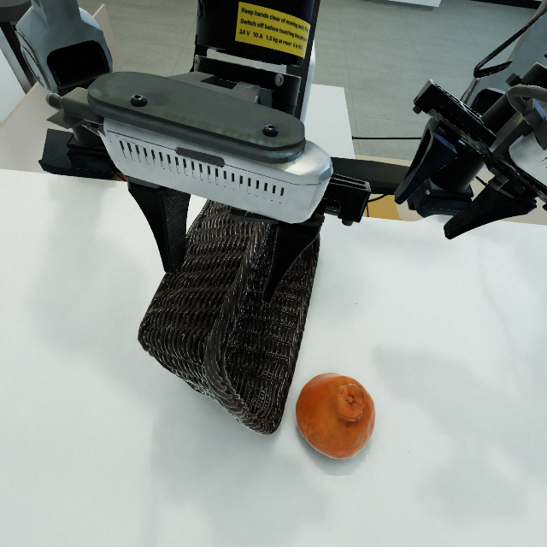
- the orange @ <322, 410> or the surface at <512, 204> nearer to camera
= surface at <512, 204>
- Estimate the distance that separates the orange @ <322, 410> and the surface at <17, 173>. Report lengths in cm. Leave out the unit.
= 61.5
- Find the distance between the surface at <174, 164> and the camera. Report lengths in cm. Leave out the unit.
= 12.0
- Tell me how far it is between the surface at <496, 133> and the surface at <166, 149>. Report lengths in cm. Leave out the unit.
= 26.2
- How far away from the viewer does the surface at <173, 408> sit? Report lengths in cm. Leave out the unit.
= 38.7
